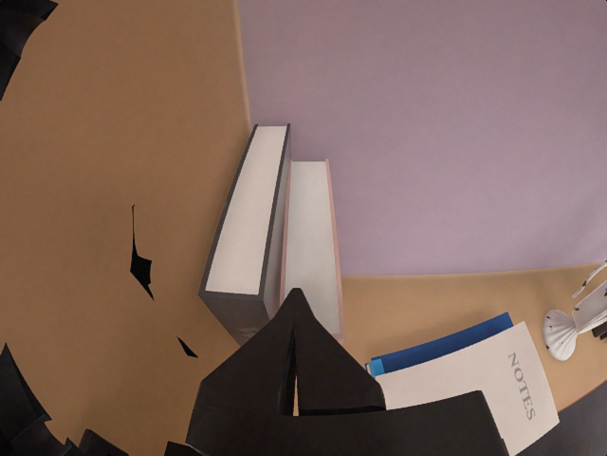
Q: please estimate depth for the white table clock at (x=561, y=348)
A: Approximately 0.271 metres.
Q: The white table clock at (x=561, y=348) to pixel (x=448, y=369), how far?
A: Around 0.309 metres.
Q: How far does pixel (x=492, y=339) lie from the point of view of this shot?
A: Roughly 0.254 metres from the viewpoint.
